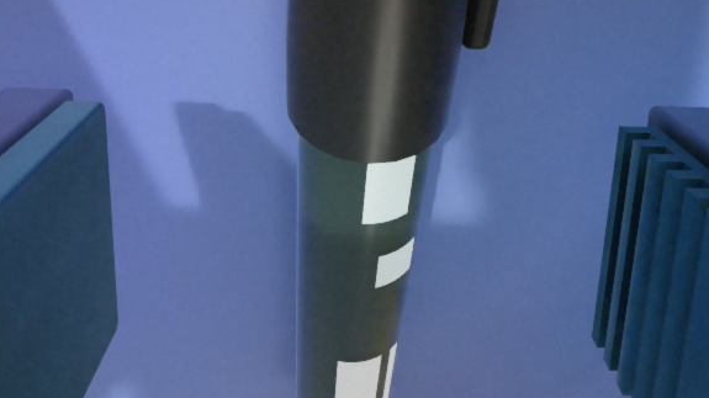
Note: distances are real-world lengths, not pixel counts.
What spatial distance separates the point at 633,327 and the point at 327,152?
0.039 metres

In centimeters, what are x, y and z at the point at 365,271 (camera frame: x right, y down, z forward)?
(0.1, 0.9, 11.6)

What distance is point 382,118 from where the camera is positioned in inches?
3.67

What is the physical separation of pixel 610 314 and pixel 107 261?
4.3 centimetres

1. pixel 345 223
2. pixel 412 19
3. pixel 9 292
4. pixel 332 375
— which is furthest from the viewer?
pixel 332 375

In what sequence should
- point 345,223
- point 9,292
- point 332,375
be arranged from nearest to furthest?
point 9,292, point 345,223, point 332,375

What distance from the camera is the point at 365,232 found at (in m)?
0.109

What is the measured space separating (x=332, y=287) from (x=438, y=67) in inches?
1.54

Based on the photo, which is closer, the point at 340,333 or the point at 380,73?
the point at 380,73

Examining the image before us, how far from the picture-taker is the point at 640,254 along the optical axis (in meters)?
0.072

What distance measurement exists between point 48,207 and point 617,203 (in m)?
0.046

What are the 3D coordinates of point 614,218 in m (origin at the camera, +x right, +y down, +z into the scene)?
(0.022, 0.002, 0.078)

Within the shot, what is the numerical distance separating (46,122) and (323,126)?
0.033 metres

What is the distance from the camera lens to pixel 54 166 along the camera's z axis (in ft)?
0.211

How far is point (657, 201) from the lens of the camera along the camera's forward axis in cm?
6.9

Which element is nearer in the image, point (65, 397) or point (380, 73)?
point (65, 397)

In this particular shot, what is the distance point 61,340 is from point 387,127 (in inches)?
1.60

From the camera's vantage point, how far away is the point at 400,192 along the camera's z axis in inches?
4.13

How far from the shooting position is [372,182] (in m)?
0.102

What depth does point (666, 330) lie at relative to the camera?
2.58 inches

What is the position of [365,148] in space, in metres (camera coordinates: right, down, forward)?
(0.001, -0.005, 0.096)

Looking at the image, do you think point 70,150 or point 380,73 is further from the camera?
point 380,73

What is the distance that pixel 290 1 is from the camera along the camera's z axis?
90mm
